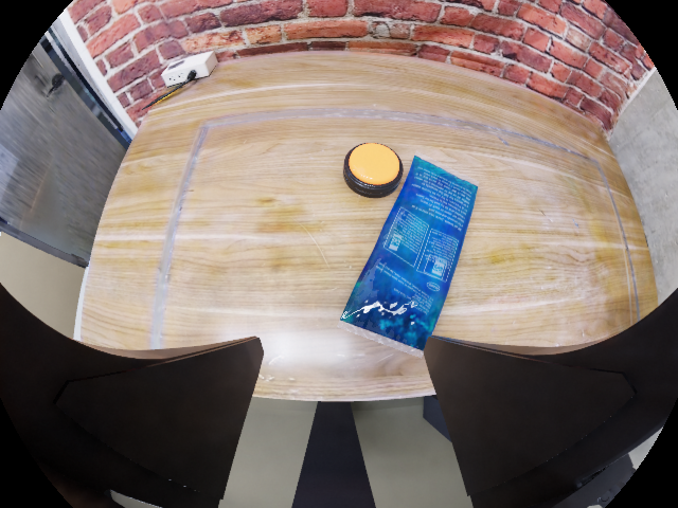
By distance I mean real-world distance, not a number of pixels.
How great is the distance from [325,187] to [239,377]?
0.322 m

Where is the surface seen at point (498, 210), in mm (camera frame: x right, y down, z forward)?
(269, -74, 365)

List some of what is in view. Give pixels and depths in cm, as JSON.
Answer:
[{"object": "white power outlet box", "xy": [182, 75], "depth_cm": 44.5}, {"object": "orange button", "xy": [374, 180], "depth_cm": 33.2}]

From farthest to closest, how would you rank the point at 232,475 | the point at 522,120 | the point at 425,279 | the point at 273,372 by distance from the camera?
the point at 232,475 → the point at 522,120 → the point at 425,279 → the point at 273,372

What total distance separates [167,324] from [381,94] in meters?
0.560

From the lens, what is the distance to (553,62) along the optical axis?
40.2 centimetres

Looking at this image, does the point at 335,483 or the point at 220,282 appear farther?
the point at 335,483

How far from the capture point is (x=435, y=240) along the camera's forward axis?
0.331m

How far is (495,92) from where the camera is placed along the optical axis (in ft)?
1.562

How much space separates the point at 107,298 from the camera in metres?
0.305

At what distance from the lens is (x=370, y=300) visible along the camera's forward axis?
1.017 ft

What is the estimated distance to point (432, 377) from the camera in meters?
0.093

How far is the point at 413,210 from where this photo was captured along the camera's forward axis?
0.345m

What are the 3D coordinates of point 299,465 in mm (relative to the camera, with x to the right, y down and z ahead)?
(-193, 1029, 924)

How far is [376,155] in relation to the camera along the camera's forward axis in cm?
34.3

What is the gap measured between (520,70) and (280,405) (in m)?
1.610

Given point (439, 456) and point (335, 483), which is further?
point (439, 456)

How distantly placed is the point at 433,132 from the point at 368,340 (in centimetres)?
37.6
